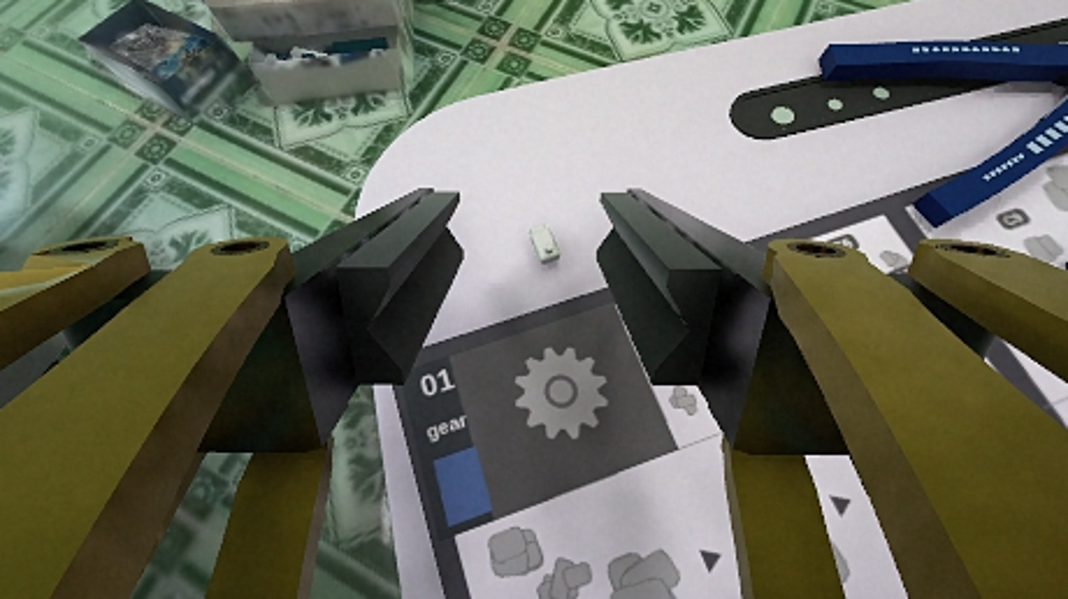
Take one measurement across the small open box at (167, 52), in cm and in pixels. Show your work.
Physical size ≈ 10.1 cm
Opposite edges: (144, 93), (187, 20)
Apparent size = √((187 - 144)² + (93 - 20)²) = 85 px
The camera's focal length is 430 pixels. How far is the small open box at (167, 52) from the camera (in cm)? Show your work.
Distance from the camera = focal length × physical size / apparent size = 430 × 10.1 / 85 = 51.1 cm
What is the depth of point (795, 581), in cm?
4.2
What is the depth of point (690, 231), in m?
0.08
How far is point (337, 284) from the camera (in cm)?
6.2
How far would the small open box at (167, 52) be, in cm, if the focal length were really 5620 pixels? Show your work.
Distance from the camera = focal length × physical size / apparent size = 5620 × 10.1 / 85 = 667.8 cm
